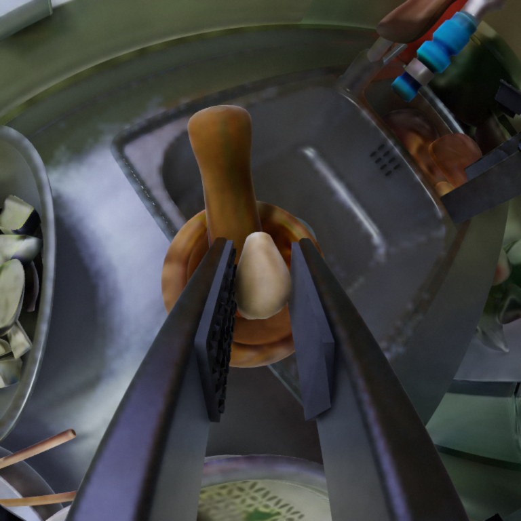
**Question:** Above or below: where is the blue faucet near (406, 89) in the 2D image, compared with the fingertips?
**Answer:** above

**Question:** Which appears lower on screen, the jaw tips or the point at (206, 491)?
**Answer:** the point at (206, 491)

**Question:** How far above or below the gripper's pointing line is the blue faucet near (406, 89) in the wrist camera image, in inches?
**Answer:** up: 4.4 inches

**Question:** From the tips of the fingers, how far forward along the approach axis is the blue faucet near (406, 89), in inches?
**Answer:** about 6.1 inches

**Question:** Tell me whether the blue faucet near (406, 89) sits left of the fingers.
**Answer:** no

